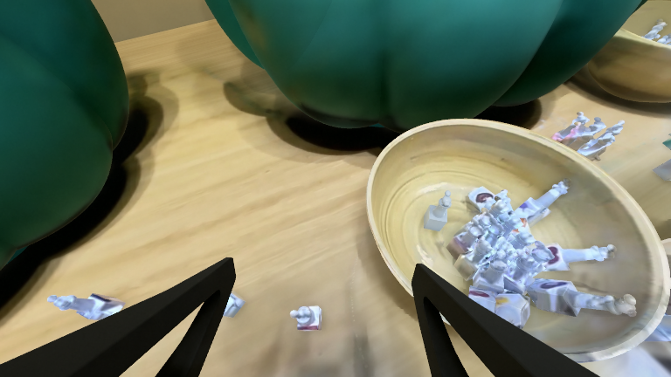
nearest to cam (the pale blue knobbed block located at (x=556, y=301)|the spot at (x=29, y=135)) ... The pale blue knobbed block located at (x=556, y=301)
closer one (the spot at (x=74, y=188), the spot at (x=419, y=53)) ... The spot at (x=419, y=53)
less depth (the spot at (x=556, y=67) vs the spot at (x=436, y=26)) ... The spot at (x=436, y=26)
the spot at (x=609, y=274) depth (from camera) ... 232mm
